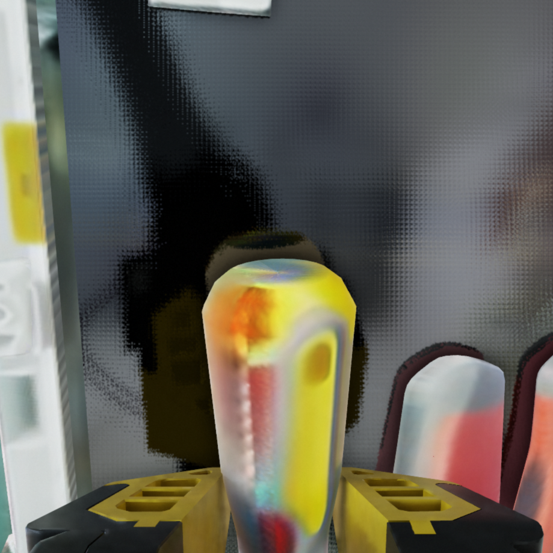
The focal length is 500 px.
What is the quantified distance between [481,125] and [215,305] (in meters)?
0.083

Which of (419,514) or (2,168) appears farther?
(2,168)

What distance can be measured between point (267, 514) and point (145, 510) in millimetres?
34

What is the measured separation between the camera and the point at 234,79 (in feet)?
0.395

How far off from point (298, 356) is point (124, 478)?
80mm

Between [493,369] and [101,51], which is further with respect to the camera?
[493,369]

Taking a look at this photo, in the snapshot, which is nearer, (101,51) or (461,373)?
(101,51)

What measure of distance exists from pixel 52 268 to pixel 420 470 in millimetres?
119

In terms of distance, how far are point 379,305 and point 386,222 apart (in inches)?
0.93

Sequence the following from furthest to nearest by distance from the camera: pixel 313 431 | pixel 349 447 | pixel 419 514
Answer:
pixel 349 447 > pixel 313 431 > pixel 419 514

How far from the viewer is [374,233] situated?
0.135 meters

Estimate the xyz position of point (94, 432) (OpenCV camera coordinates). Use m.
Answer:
(-0.052, 0.045, 0.143)

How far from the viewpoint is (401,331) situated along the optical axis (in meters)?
0.145

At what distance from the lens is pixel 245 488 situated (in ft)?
0.393

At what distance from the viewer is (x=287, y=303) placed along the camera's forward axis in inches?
4.06

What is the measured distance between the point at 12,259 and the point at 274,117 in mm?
75

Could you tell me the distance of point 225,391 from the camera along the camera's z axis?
113mm

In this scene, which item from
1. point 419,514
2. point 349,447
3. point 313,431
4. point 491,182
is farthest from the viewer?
point 349,447

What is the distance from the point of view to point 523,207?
0.137m

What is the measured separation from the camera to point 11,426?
0.458 ft

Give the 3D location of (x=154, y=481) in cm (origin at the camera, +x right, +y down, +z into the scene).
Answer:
(-2.9, 4.9, 12.0)

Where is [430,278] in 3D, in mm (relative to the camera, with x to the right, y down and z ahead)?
(43, 1, 141)

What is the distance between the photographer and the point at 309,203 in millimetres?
131
